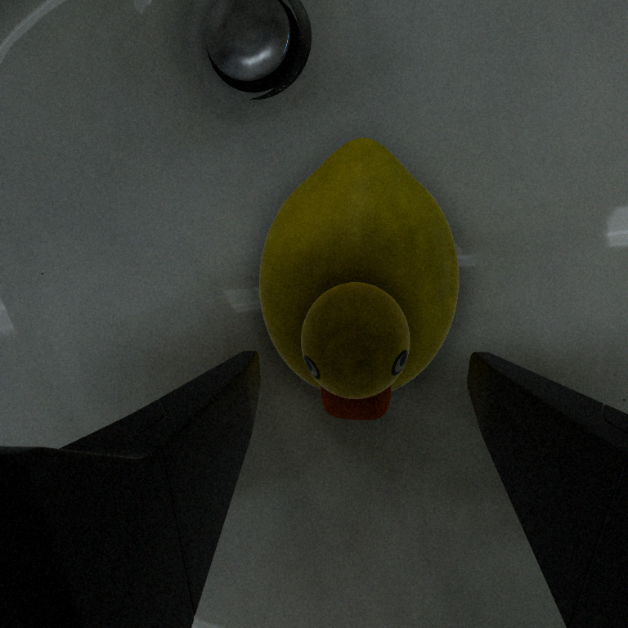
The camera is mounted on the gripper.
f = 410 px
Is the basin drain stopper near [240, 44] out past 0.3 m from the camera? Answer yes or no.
no
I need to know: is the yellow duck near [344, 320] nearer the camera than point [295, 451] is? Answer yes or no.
yes
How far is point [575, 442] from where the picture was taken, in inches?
2.6 in
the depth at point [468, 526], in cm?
16.8 cm
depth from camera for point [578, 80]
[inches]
6.1 in
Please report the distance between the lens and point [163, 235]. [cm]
17.4 cm
